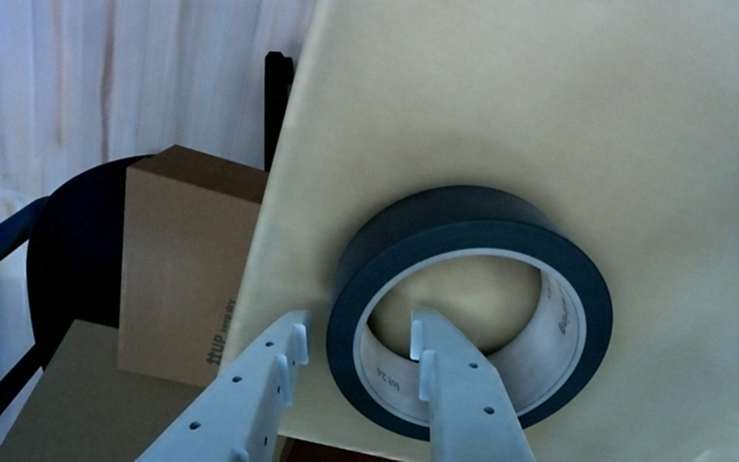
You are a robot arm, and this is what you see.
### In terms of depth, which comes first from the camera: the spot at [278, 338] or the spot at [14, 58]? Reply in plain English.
Should be the spot at [278, 338].

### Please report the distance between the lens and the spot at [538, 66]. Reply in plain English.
Depth: 79 millimeters.

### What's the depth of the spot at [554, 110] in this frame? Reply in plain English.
Roughly 83 millimeters.

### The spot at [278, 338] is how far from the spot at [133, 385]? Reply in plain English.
Best guess: 489 millimeters.

